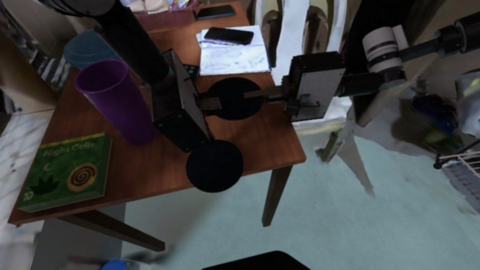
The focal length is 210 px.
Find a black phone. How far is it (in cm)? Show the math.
Position in the image: (227, 7)
Edge pixels: (196, 15), (233, 9)
Span in pixels = √((233 − 196)² + (15 − 9)²) = 37 px
Actual span ≈ 14.3 cm
Distance from the camera = focal length × actual span ÷ span in pixels = 210 × 14.3 ÷ 37 = 81.2 cm
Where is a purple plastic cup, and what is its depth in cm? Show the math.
Position in the image: (124, 107)
Edge pixels: (104, 117), (137, 86)
Span in pixels = √((137 − 104)² + (117 − 86)²) = 45 px
Actual span ≈ 8.5 cm
Distance from the camera = focal length × actual span ÷ span in pixels = 210 × 8.5 ÷ 45 = 39.7 cm
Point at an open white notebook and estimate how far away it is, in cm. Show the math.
Position in the image: (215, 59)
Edge pixels: (201, 53), (266, 48)
Span in pixels = √((266 − 201)² + (53 − 48)²) = 65 px
Actual span ≈ 20.9 cm
Distance from the camera = focal length × actual span ÷ span in pixels = 210 × 20.9 ÷ 65 = 67.5 cm
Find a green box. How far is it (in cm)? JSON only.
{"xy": [84, 175], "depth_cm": 40.8}
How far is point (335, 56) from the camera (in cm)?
37.4
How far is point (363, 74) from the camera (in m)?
0.420
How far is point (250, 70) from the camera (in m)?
0.610
